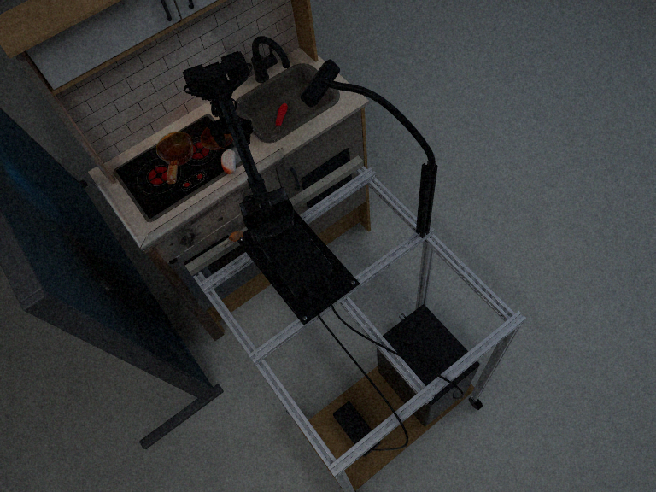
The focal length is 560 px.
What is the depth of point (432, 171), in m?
0.982
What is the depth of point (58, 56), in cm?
105.8
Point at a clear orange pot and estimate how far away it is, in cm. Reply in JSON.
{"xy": [173, 155], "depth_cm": 136.4}
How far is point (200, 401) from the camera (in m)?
1.702
